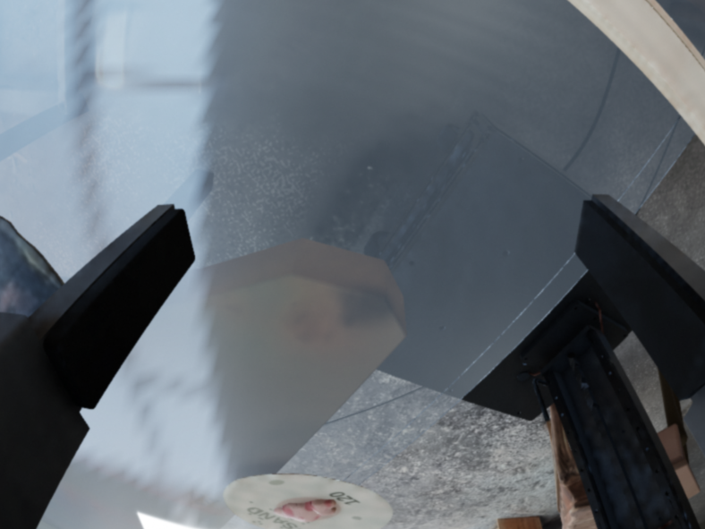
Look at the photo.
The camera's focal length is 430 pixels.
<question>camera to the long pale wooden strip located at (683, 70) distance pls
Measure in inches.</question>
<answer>2.9 inches.</answer>
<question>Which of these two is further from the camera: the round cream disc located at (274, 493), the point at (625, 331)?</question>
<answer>The point at (625, 331).</answer>
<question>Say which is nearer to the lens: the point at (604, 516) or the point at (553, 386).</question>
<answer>The point at (604, 516).</answer>
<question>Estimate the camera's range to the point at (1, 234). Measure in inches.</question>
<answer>4.5 inches.</answer>
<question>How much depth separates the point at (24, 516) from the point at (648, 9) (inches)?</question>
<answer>1.3 inches.</answer>
